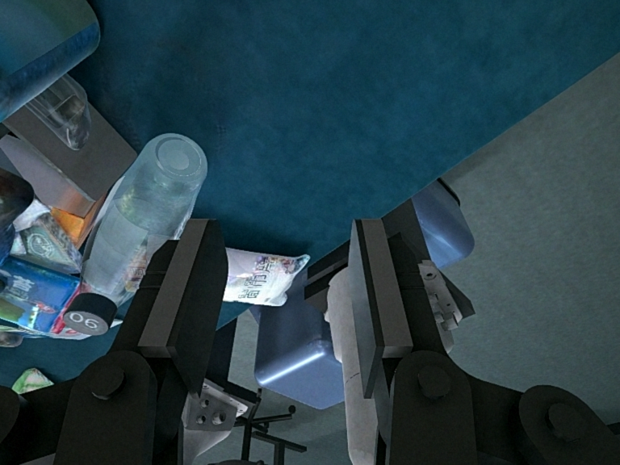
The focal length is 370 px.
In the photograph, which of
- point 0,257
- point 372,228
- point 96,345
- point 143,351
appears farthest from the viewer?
point 96,345

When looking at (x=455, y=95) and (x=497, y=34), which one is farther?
(x=455, y=95)

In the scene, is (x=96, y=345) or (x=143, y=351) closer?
(x=143, y=351)

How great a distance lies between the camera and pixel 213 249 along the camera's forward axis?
0.295ft

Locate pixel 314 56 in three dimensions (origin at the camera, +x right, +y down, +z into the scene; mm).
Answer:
(4, -157, 330)

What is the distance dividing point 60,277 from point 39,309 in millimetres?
71

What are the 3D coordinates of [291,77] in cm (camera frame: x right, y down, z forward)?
(-1.8, -14.4, 34.2)

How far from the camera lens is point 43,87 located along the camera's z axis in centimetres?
25.1

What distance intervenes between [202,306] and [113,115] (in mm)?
359

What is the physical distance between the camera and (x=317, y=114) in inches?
14.45

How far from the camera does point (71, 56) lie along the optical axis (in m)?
0.27

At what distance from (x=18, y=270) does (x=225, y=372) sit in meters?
0.51

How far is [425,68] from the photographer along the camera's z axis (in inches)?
13.28

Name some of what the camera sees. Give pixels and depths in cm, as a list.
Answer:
- white tissue pack (249, 269): 45.6 cm
- clear bottle (147, 210): 29.0 cm

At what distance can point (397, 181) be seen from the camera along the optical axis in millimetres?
423

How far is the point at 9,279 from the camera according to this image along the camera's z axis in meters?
0.38

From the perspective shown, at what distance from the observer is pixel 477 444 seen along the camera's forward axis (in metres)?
0.06

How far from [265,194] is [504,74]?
27.1 cm
